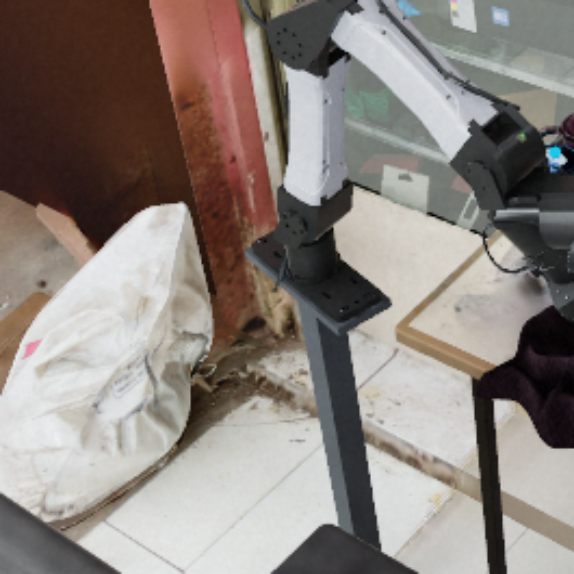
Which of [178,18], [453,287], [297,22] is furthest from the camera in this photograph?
[178,18]

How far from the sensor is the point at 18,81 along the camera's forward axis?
302.0 centimetres

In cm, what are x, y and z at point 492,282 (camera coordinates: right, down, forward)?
(25.1, -0.5, 182.8)

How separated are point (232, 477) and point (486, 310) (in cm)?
90.6

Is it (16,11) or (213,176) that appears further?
(16,11)

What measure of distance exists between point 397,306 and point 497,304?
0.776 m

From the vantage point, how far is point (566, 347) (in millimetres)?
1717

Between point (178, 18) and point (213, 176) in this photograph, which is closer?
point (178, 18)

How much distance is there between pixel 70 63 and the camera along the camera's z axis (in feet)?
9.327

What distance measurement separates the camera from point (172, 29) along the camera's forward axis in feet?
7.816

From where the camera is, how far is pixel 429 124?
1.534m

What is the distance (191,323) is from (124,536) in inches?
14.72

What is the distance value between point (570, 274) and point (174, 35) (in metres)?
1.018

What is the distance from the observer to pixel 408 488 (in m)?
2.500

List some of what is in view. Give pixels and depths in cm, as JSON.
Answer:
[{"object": "white sack", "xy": [122, 403], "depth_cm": 244.2}, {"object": "dark purple cloth", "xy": [549, 371], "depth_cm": 167.3}]

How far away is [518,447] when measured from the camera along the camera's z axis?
8.048 ft

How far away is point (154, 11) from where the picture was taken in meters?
2.388

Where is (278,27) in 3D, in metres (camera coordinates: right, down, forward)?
(-0.009, -0.272, 1.581)
